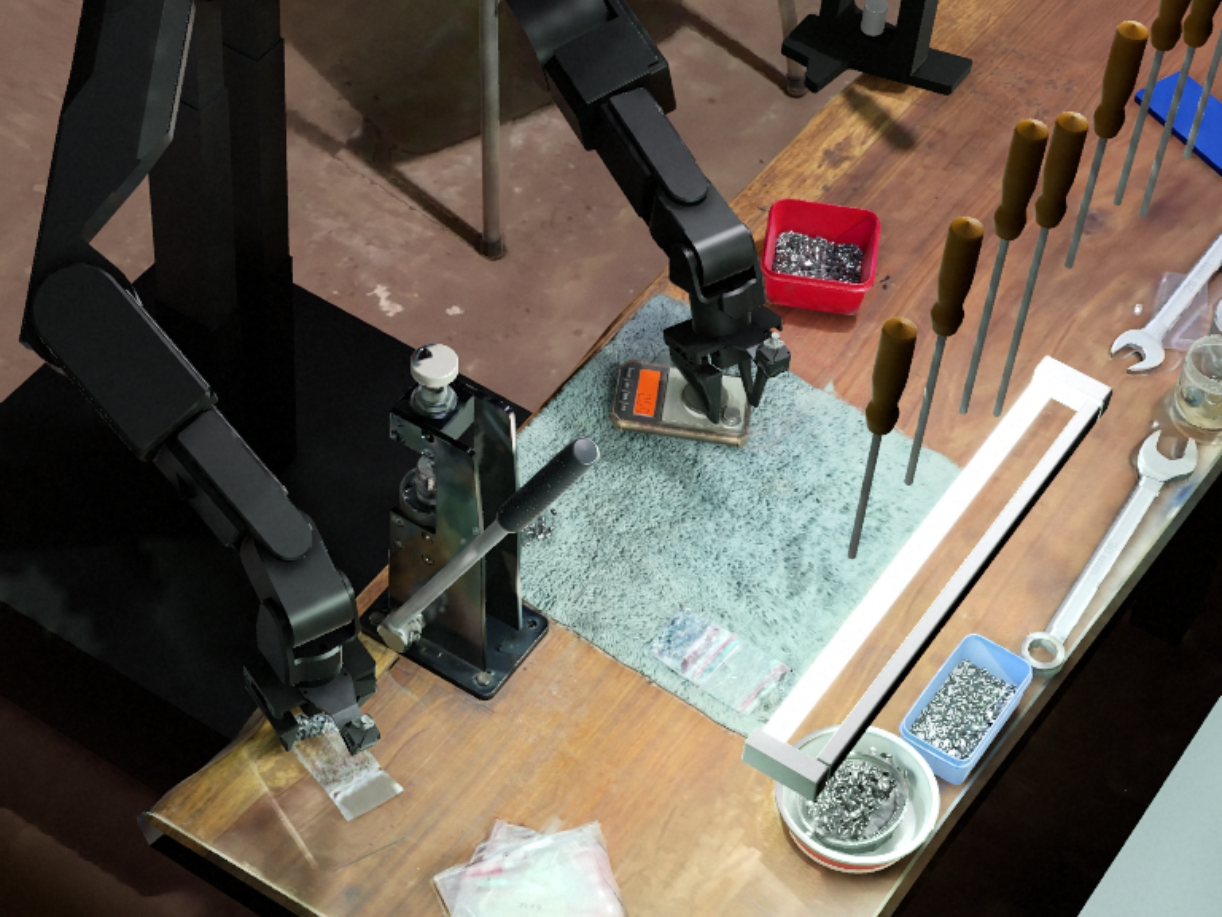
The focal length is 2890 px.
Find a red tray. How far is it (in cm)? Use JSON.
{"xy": [831, 218], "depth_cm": 304.8}
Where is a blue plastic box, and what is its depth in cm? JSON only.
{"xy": [952, 769], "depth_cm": 261.9}
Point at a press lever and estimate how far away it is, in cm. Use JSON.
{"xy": [556, 483], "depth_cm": 234.4}
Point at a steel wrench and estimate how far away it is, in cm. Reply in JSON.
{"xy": [1120, 530], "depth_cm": 284.3}
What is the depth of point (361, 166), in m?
4.176
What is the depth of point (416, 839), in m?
2.567
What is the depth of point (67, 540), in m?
3.404
